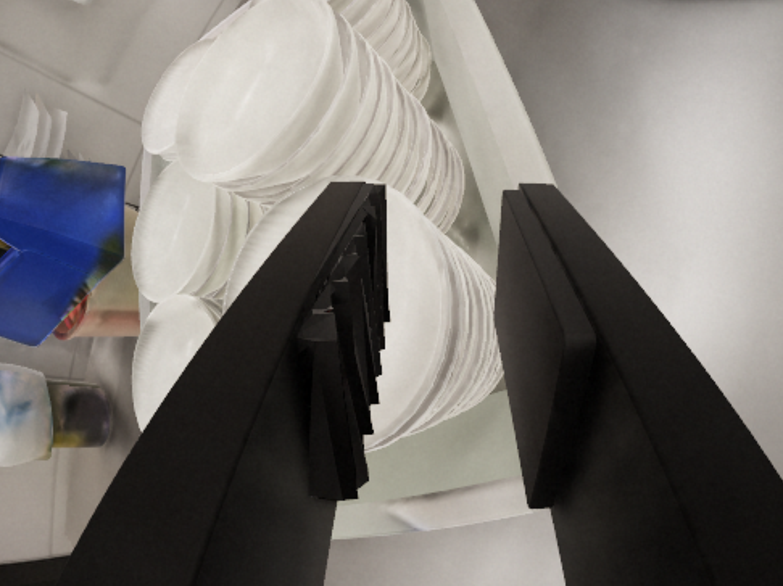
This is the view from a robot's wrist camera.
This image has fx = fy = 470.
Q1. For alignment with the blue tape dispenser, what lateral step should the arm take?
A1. 11 in left

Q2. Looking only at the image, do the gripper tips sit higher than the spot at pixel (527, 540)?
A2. Yes

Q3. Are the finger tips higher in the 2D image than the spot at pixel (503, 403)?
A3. Yes

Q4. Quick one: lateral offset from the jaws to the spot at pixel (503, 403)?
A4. 1 in right

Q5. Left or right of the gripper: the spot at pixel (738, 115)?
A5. Right

